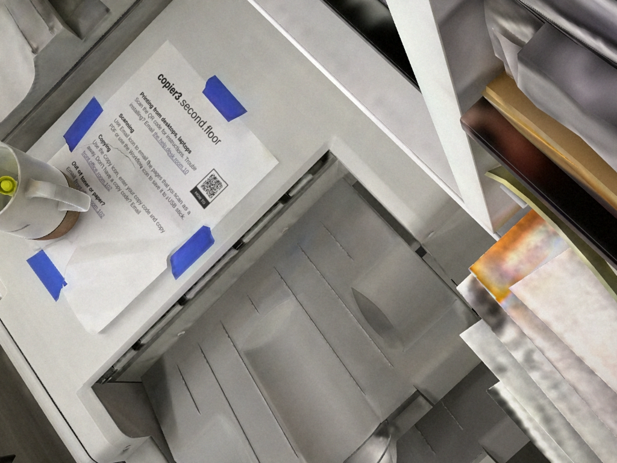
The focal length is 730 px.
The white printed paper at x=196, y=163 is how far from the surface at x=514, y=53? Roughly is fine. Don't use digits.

sixty-nine centimetres

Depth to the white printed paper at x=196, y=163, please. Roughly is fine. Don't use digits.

eighty centimetres

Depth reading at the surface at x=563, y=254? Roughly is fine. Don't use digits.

twenty-seven centimetres

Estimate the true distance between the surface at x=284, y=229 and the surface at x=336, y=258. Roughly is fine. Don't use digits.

eight centimetres

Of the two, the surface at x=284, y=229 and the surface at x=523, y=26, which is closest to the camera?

the surface at x=523, y=26

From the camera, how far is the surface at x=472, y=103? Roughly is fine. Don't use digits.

sixteen centimetres

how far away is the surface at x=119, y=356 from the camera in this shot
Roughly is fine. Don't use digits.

seventy-nine centimetres

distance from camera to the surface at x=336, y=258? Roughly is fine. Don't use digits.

eighty centimetres

